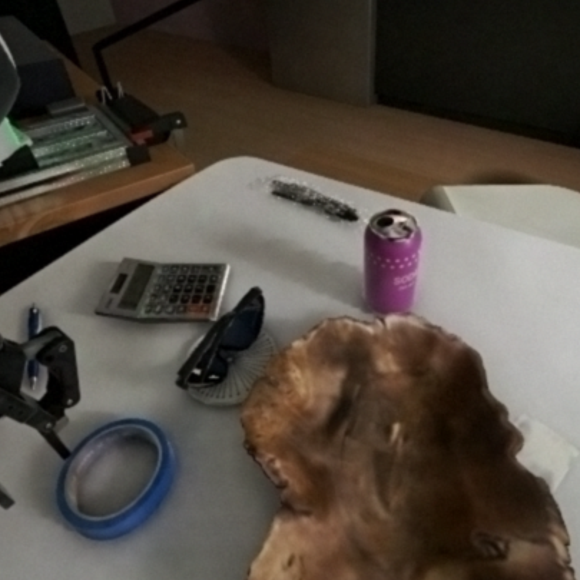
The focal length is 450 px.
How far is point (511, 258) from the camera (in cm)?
64.2
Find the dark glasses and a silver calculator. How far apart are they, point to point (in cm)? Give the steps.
Dark glasses: at (226, 337), depth ≈ 52.3 cm
Silver calculator: at (205, 285), depth ≈ 59.1 cm
Offset in the image plane ≈ 6.8 cm
Depth offset = 59.1 - 52.3 = 6.8 cm
Distance = √(offset in the image plane² + depth offset²) = √(6.8² + 6.8²) = 9.6 cm
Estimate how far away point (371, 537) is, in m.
0.36
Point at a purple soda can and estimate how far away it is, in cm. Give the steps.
Location: (390, 259)
Edge pixels: (363, 261), (419, 262)
Size in pixels = √((419 - 363)² + (262 - 261)²) = 56 px
Physical size ≈ 6.3 cm
Distance from the camera = focal length × physical size / size in pixels = 450 × 6.3 / 56 = 50.6 cm
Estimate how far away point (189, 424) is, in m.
0.46
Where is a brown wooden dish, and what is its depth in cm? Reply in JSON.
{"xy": [348, 450], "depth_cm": 41.6}
